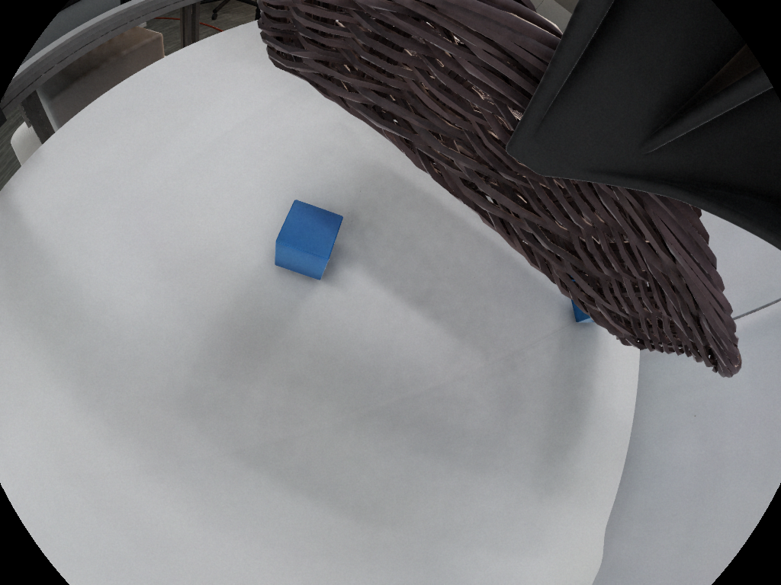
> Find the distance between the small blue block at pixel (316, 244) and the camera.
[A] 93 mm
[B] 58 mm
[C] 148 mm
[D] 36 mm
C
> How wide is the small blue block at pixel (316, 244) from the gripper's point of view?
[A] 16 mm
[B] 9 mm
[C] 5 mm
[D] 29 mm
D
